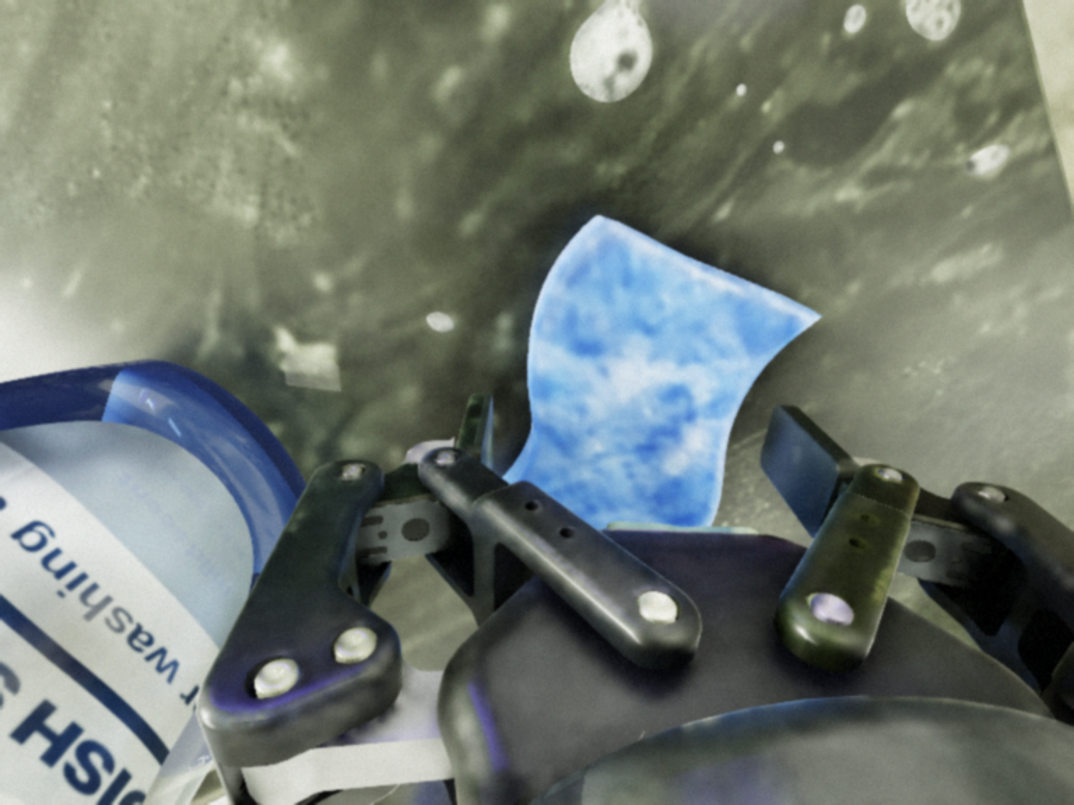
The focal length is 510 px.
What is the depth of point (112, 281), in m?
0.160
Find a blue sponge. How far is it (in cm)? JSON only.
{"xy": [607, 431], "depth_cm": 15.8}
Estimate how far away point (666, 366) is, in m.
0.149
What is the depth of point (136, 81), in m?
0.139
